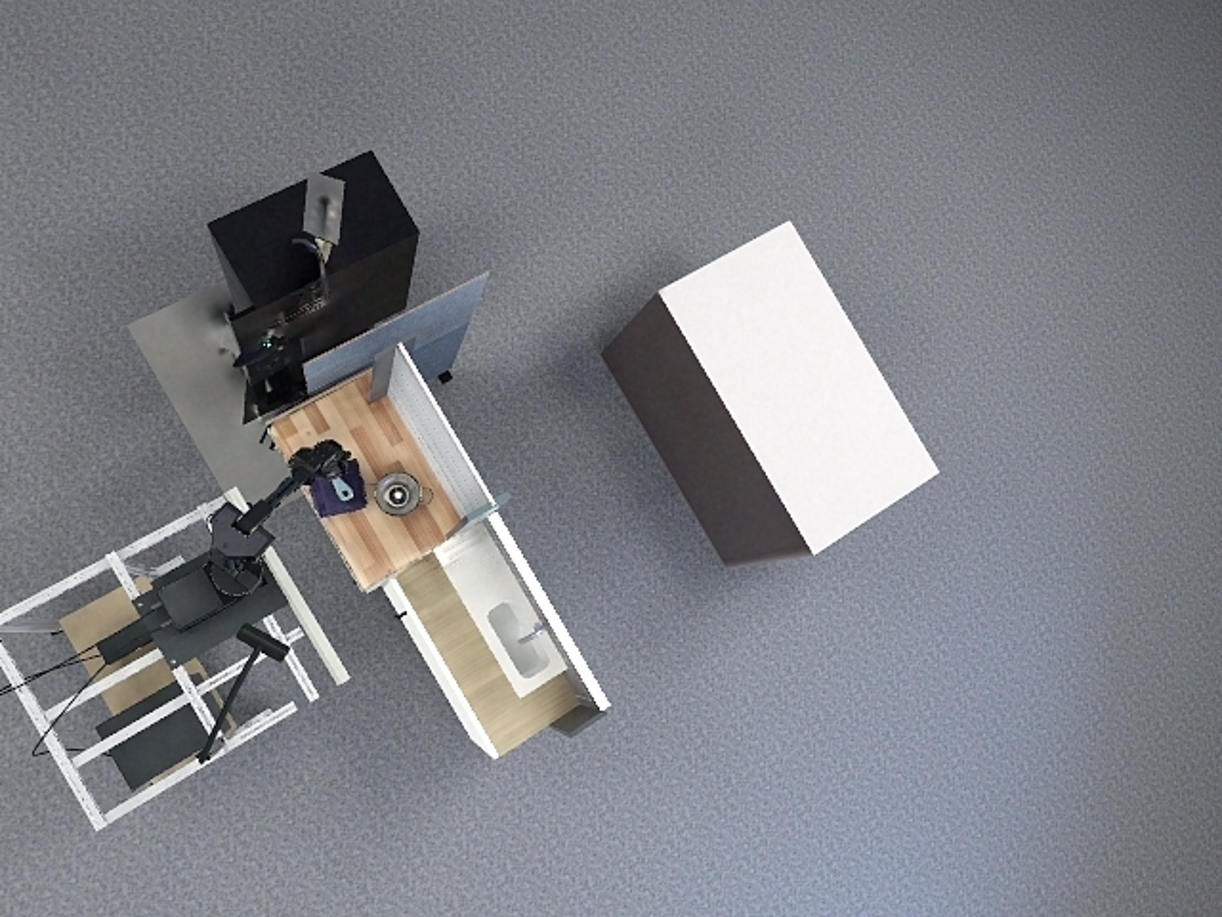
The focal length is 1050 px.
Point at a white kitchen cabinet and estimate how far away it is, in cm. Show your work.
Location: (445, 675)
Opposite edges: (387, 584), (486, 752)
Size in pixels = sqrt((486 - 387)^2 + (752 - 584)^2) = 195 px
Real size ≈ 45.5 cm
Depth = focal length * real size / size in pixels = 1050 * 45.5 / 195 = 245.0 cm
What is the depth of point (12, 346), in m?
2.675
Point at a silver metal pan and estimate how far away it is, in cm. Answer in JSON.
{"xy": [401, 480], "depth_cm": 225.5}
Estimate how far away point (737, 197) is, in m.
3.237
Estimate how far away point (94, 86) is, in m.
2.825
